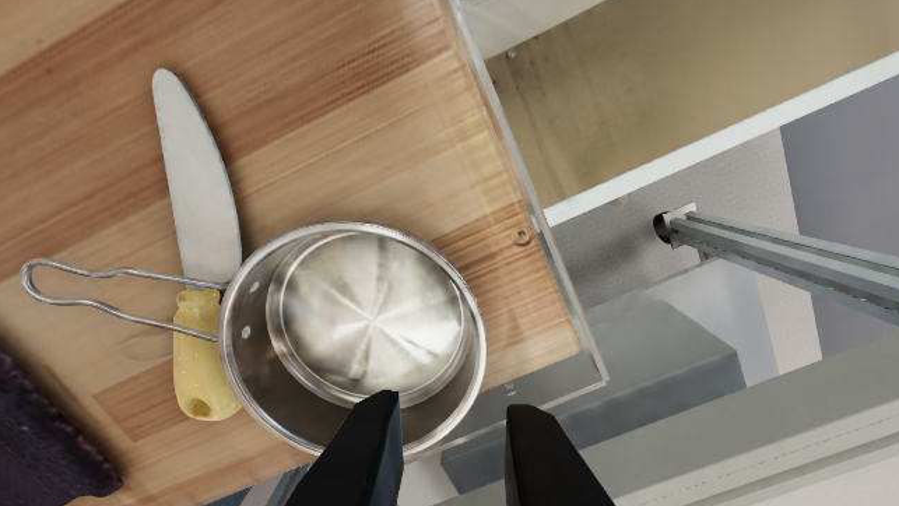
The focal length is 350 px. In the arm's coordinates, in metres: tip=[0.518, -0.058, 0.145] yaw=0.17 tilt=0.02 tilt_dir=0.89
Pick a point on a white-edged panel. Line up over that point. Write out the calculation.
White-edged panel: at (688, 154)
Going straight down, the gripper lands at: (458, 327)
Error right in the picture ≈ 0.138 m
Error up in the picture ≈ 0.073 m
Picture right, in the arm's axes = (cos(yaw), sin(yaw)) = (cos(0.17), sin(0.17)) = (0.986, 0.169)
Picture up, in the arm's axes = (-sin(yaw), cos(yaw)) = (-0.169, 0.986)
Move = error right × picture right + error up × picture up = 0.138 × (0.986, 0.169) + 0.073 × (-0.169, 0.986) = (0.124, 0.095) m
New position = tip + move = (0.518, -0.058) + (0.124, 0.095) = (0.642, 0.037) m
Distance to move = √(0.124² + 0.095²) = 0.156 m
Lined up to begin with (within 0.02 m)? 0.156 ≥ 0.02, so no
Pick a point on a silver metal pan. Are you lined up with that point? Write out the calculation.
Silver metal pan: at (327, 295)
Going straight down, the gripper lands at: (458, 327)
Error right in the picture ≈ -0.055 m
Error up in the picture ≈ 0.015 m
Picture right, in the arm's axes = (cos(yaw), sin(yaw)) = (cos(0.17), sin(0.17)) = (0.986, 0.169)
Picture up, in the arm's axes = (-sin(yaw), cos(yaw)) = (-0.169, 0.986)
Move = error right × picture right + error up × picture up = -0.055 × (0.986, 0.169) + 0.015 × (-0.169, 0.986) = (-0.057, 0.005) m
New position = tip + move = (0.518, -0.058) + (-0.057, 0.005) = (0.461, -0.053) m
Distance to move = √((-0.057)² + 0.005²) = 0.057 m
Lined up (within 0.02 m)? 0.057 ≥ 0.02, so no
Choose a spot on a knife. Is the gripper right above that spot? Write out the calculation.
Knife: at (206, 183)
Going straight down, the gripper lands at: (458, 327)
Error right in the picture ≈ -0.094 m
Error up in the picture ≈ 0.062 m
Picture right, in the arm's axes = (cos(yaw), sin(yaw)) = (cos(0.17), sin(0.17)) = (0.986, 0.169)
Picture up, in the arm's axes = (-sin(yaw), cos(yaw)) = (-0.169, 0.986)
Move = error right × picture right + error up × picture up = -0.094 × (0.986, 0.169) + 0.062 × (-0.169, 0.986) = (-0.103, 0.045) m
New position = tip + move = (0.518, -0.058) + (-0.103, 0.045) = (0.415, -0.013) m
Distance to move = √((-0.103)² + 0.045²) = 0.112 m
Lined up (within 0.02 m)? 0.112 ≥ 0.02, so no
